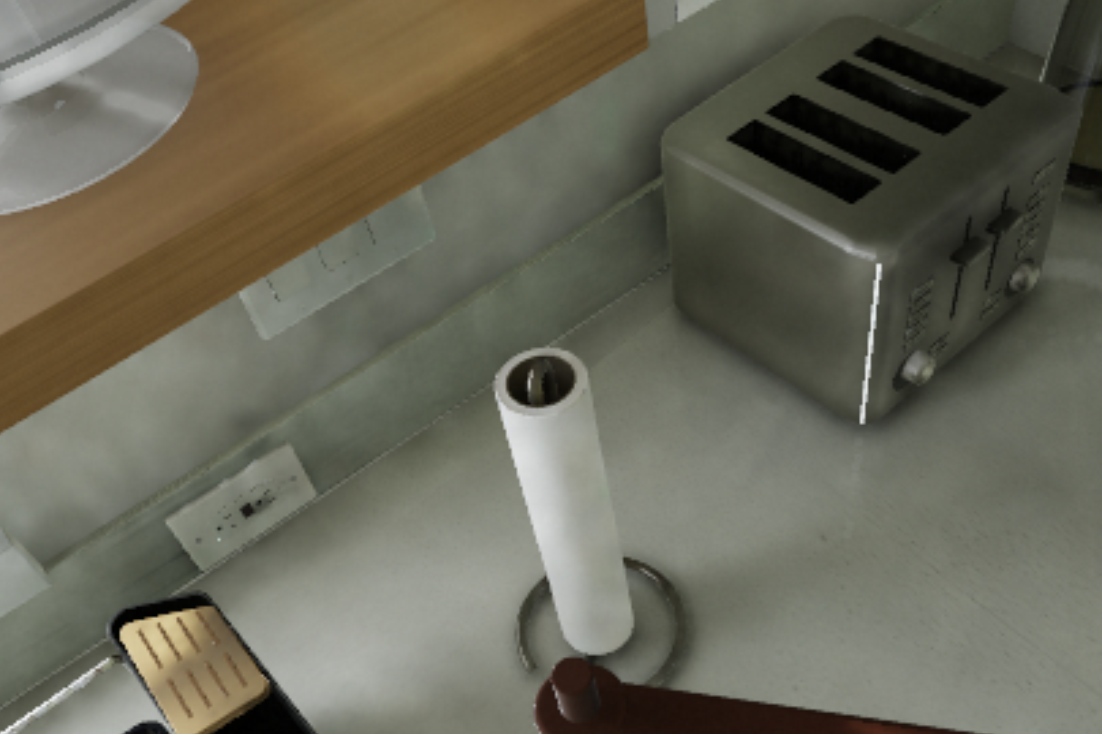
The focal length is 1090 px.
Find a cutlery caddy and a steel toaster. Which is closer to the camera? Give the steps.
Cutlery caddy: at (210, 672), depth ≈ 69.7 cm
Steel toaster: at (839, 140), depth ≈ 94.5 cm
Compare the depths: 69.7 < 94.5
Closer: cutlery caddy
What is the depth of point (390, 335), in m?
0.97
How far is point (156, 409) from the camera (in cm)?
86.1
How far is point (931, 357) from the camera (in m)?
0.97
